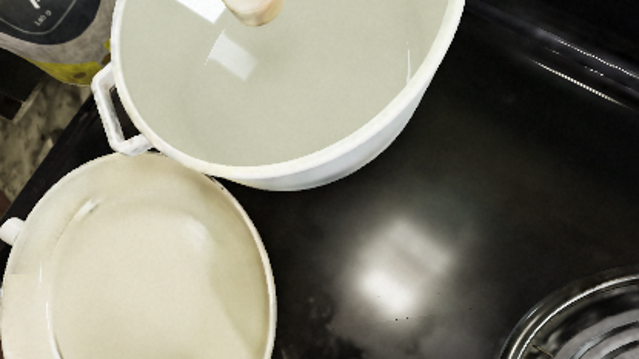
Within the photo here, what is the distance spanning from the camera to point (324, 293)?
1.162 ft

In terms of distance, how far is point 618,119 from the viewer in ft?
1.203

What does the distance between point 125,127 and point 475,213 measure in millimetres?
358

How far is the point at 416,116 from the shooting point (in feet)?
1.263

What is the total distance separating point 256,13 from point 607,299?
32.2 centimetres

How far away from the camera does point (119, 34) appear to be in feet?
0.984

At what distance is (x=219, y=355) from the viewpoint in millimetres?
332

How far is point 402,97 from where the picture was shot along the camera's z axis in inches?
10.12

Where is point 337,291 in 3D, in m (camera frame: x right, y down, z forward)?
(0.012, 0.102, 0.353)

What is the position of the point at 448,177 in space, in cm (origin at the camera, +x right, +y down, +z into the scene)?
(9.8, 0.3, 36.9)

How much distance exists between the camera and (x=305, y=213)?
374 mm

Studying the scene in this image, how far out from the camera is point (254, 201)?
382 millimetres

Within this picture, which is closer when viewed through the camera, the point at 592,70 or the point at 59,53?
the point at 592,70

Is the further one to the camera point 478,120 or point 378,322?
point 478,120

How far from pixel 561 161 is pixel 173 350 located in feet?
1.174

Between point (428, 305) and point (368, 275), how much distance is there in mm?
51
